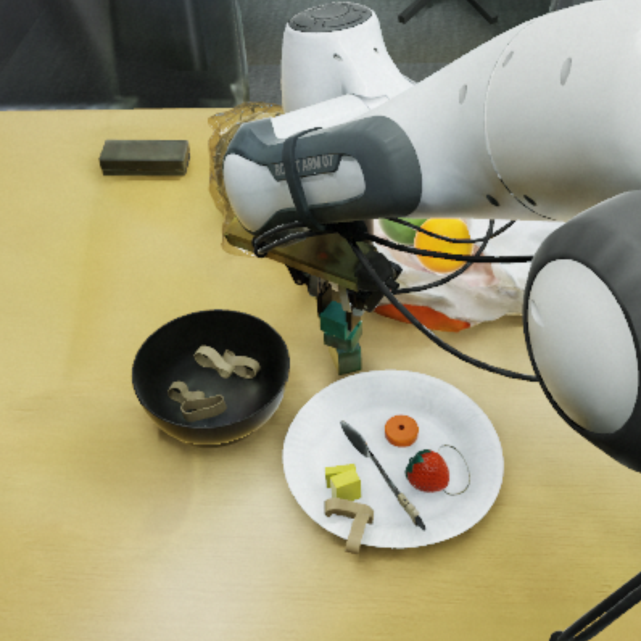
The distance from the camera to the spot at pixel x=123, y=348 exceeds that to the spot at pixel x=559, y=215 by 61.3 centimeters.
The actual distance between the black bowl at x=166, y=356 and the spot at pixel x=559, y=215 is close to 63.8 centimeters.
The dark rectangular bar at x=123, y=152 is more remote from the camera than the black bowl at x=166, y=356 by 29.2 centimeters.
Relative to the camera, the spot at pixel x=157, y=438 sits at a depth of 97.4 centimeters.
